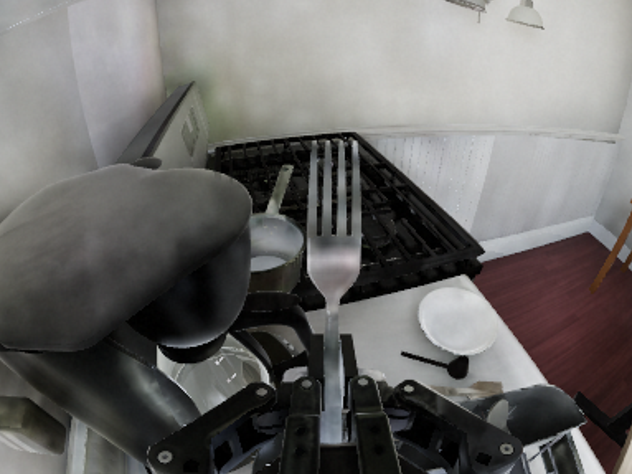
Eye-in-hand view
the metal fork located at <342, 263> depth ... 151 millimeters.
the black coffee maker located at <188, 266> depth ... 156 millimeters.
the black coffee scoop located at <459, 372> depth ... 395 millimeters.
